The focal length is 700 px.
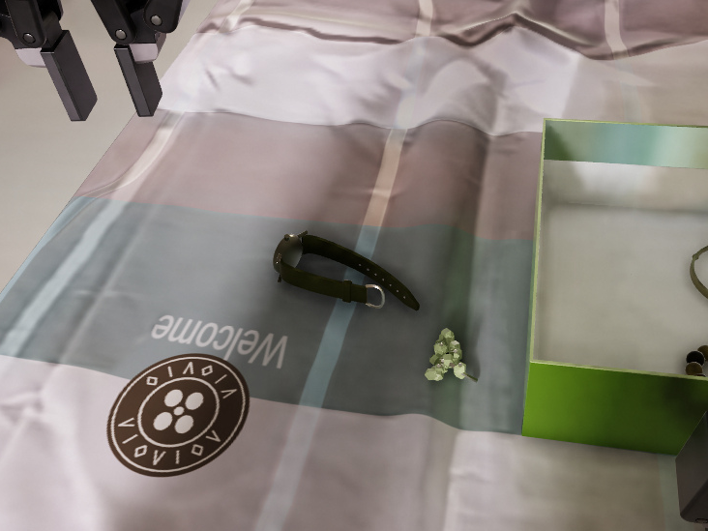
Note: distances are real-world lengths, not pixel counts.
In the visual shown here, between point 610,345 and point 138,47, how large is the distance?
1.020ft

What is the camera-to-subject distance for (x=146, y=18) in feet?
1.001

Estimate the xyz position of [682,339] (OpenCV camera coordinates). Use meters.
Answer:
(0.202, 0.046, 0.419)

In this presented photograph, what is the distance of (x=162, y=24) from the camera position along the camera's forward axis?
307 millimetres

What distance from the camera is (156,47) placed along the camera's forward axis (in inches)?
12.62

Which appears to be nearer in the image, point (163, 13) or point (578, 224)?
point (163, 13)

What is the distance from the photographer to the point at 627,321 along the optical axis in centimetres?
43.3

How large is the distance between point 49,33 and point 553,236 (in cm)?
33.6

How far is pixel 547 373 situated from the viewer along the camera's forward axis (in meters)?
0.340

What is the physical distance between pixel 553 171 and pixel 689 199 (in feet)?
0.323

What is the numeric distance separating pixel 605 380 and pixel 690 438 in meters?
0.058

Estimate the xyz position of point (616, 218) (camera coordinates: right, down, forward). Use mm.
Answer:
(190, -34, 497)

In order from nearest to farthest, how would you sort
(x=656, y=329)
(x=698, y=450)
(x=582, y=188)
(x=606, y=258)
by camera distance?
1. (x=698, y=450)
2. (x=656, y=329)
3. (x=606, y=258)
4. (x=582, y=188)

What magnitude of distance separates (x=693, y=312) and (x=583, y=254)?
80mm

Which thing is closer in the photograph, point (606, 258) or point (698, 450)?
point (698, 450)

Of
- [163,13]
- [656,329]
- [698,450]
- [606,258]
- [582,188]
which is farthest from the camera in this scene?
[582,188]

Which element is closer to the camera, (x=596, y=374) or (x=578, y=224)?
(x=596, y=374)

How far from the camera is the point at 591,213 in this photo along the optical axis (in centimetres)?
50.3

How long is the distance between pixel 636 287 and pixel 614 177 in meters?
0.087

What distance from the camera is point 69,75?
1.102ft

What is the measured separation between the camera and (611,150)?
47.5 centimetres

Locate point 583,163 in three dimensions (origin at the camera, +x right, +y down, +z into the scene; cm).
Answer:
(16.3, -7.2, 48.8)

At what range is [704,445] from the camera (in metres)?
0.261
